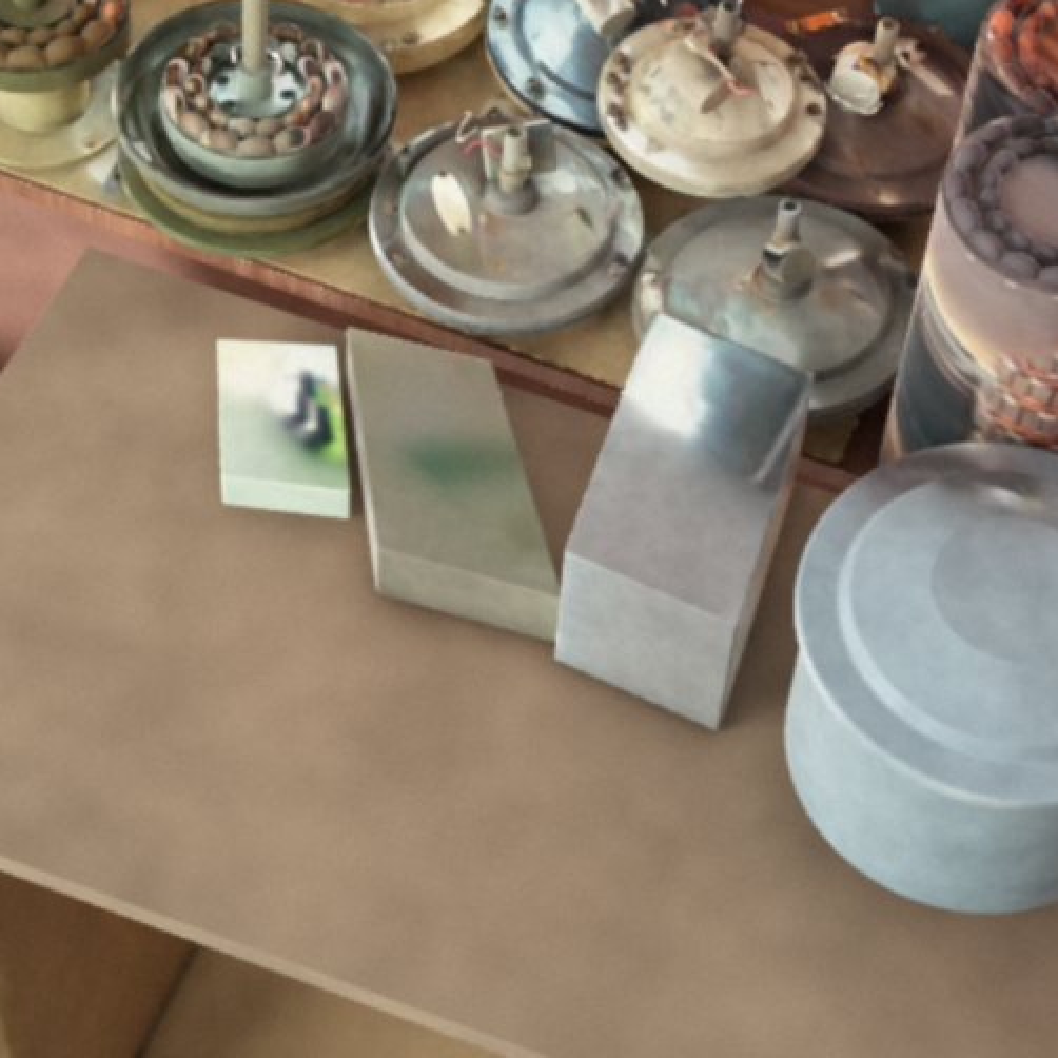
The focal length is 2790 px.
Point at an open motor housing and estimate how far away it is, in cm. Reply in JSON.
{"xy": [226, 194], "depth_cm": 188.2}
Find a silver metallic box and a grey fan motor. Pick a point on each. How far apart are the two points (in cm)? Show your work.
Silver metallic box: at (683, 409), depth ≈ 173.8 cm
Grey fan motor: at (565, 220), depth ≈ 190.2 cm
Gap in the image plane ≈ 14.6 cm
Depth gap = 190.2 - 173.8 = 16.4 cm
Distance = √(gap in the image plane² + depth gap²) = √(14.6² + 16.4²) = 22.0 cm
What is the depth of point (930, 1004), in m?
1.62
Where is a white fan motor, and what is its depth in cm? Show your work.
Pixel: (763, 104)
Edges: (609, 140), (815, 72)
Apparent size = √((815 - 609)² + (140 - 72)²) = 217 px
True size ≈ 15.9 cm
Depth = focal length · true size / apparent size = 2790 · 15.9 / 217 = 204.4 cm
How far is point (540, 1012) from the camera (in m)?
1.59
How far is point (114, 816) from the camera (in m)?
1.65
